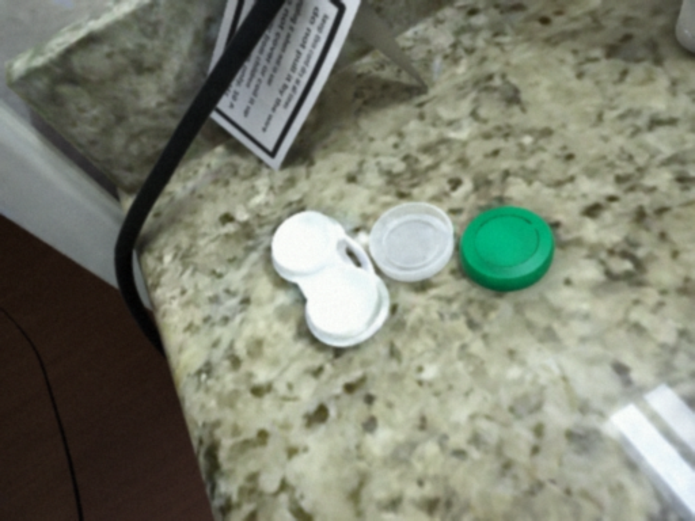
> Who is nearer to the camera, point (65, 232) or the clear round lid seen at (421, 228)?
The clear round lid seen at (421, 228)
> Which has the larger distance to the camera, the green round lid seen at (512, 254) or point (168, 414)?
Point (168, 414)
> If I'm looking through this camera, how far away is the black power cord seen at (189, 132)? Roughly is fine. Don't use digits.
Seven inches
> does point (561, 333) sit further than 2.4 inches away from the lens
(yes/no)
Yes
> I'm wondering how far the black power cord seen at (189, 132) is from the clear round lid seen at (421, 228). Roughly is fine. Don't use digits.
Four inches
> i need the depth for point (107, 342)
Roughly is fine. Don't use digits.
Fifty inches
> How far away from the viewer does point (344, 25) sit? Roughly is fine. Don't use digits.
Seven inches
